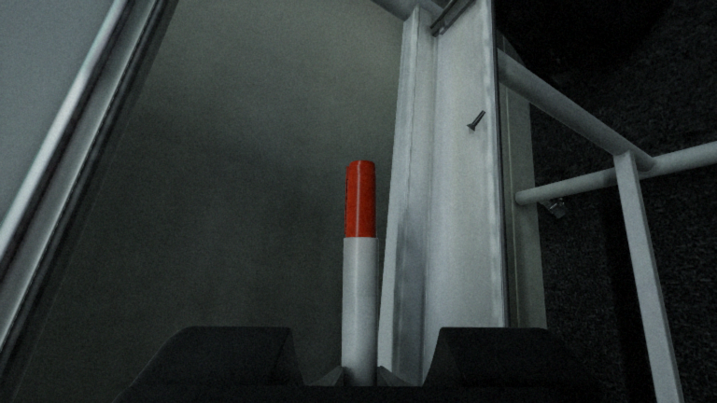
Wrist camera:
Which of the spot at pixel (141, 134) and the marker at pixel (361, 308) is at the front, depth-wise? The marker at pixel (361, 308) is in front.
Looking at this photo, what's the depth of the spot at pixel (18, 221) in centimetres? I'd say 11.8 centimeters.
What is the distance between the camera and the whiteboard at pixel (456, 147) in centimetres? Roughly 23.6 centimeters from the viewpoint.
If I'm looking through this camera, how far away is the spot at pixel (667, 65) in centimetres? About 66.2 centimeters.
